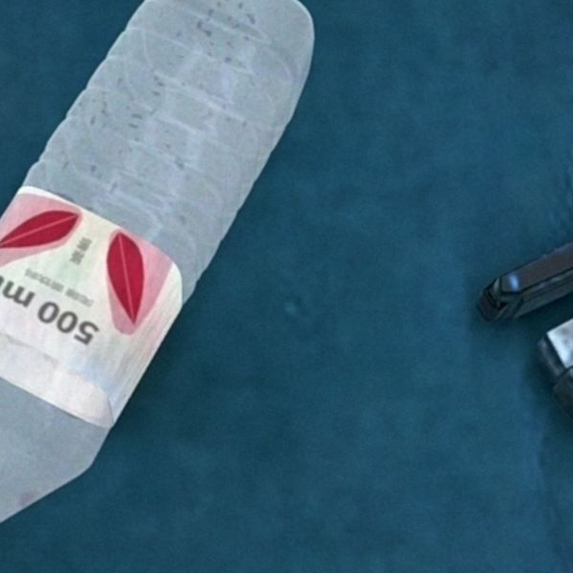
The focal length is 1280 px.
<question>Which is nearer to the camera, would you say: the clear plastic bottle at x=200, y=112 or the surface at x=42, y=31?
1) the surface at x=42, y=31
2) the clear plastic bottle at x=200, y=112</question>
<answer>2</answer>
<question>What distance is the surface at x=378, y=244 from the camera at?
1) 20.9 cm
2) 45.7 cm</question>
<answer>2</answer>
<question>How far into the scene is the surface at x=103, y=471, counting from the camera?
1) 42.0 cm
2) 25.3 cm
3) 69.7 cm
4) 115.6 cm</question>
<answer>1</answer>
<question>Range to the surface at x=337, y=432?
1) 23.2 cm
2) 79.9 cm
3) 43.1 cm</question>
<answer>3</answer>
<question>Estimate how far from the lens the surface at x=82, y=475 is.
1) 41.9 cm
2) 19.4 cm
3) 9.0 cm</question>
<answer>1</answer>
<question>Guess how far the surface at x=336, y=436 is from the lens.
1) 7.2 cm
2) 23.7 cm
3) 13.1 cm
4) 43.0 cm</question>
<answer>4</answer>
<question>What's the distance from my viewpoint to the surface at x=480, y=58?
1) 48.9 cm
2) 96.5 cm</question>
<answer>1</answer>
